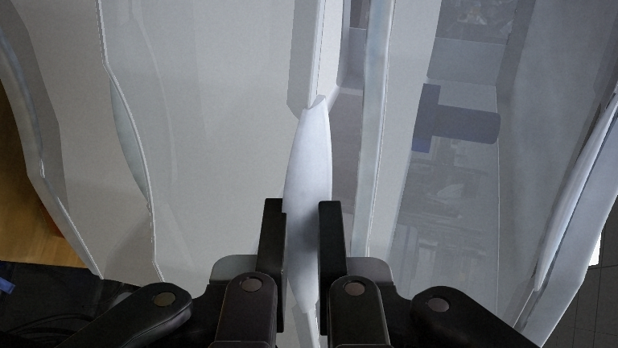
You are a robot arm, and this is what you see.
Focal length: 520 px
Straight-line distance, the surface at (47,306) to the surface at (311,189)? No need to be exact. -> 1.5 m
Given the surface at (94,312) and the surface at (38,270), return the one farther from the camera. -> the surface at (94,312)
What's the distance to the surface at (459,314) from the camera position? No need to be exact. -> 0.1 m
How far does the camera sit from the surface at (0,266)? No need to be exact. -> 1.3 m
